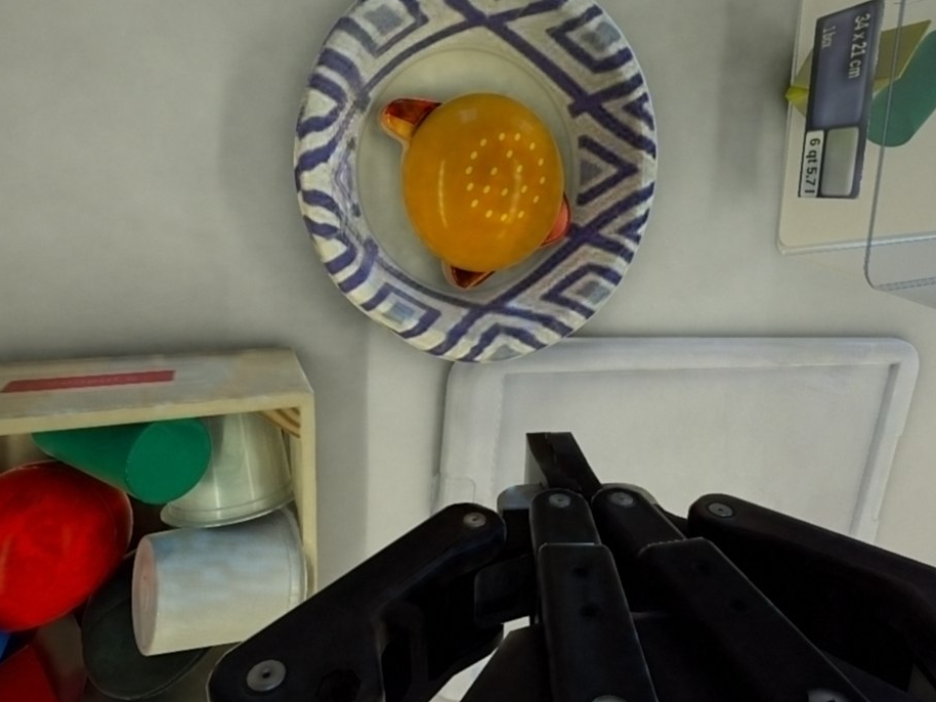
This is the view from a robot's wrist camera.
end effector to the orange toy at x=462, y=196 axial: 3.3 inches
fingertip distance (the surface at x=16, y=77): 8.3 inches
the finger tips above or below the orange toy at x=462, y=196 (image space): below
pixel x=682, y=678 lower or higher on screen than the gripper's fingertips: lower
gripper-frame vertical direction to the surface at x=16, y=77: up
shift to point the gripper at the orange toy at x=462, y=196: 0.7 inches left; 2.8 inches up
